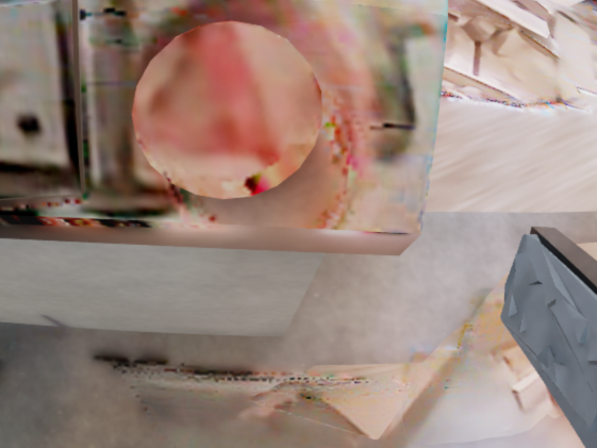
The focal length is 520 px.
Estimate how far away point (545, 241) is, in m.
0.066
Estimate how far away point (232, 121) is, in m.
0.137
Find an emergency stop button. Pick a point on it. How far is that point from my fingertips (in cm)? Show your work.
Where the fingertips would meet: pixel (228, 269), depth: about 7.1 cm
Emergency stop button: pixel (236, 92), depth: about 13.3 cm
Forward = object depth - fingertip depth = 13.3 - 7.1 = 6.2 cm
Right of the fingertips: about 0.0 cm
Down from the fingertips: about -4.3 cm
Distance = sqrt(forward^2 + right^2 + down^2) = sqrt(6.2^2 + 0.0^2 + (-4.3)^2) = 7.5 cm
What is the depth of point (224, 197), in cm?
15.3
